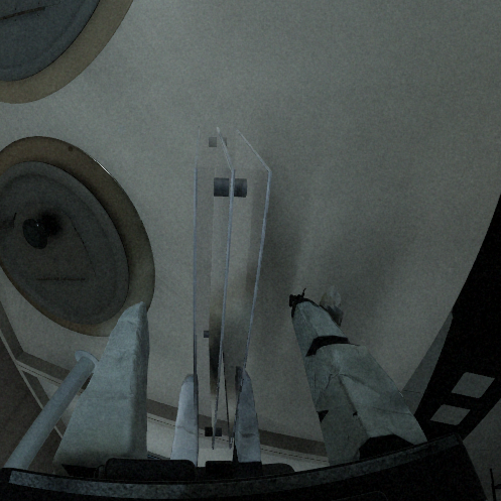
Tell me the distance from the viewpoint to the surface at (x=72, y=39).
219 mm

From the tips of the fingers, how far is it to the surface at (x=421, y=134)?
225 mm

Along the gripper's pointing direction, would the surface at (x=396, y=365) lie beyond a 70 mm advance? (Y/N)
Y

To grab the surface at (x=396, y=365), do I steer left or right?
right

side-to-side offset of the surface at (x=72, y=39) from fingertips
left by 129 mm

